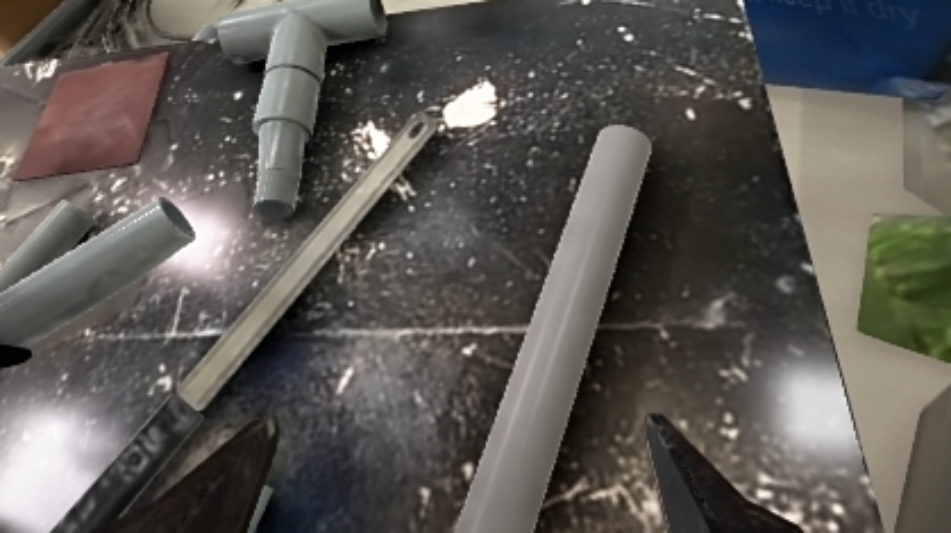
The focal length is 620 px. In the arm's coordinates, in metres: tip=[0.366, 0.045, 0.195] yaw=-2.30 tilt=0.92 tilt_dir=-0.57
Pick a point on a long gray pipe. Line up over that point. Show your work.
Long gray pipe: pixel (545, 361)
Spot straight below the gripper: (557, 508)
Error right in the image ≈ 0.002 m
Error up in the image ≈ 0.049 m
Image right, in the arm's axes = (cos(yaw), sin(yaw)) = (cos(-2.30), sin(-2.30)) = (-0.666, -0.746)
Image up, in the arm's axes = (-sin(yaw), cos(yaw)) = (0.746, -0.666)
Move = error right × image right + error up × image up = 0.002 × (-0.666, -0.746) + 0.049 × (0.746, -0.666) = (0.035, -0.034) m
Target = tip + move = (0.366, 0.045) + (0.035, -0.034) = (0.401, 0.011) m
Distance to move = √(0.035² + (-0.034)²) = 0.049 m
Lined up before the move (within 0.02 m)? 0.049 ≥ 0.02, so no
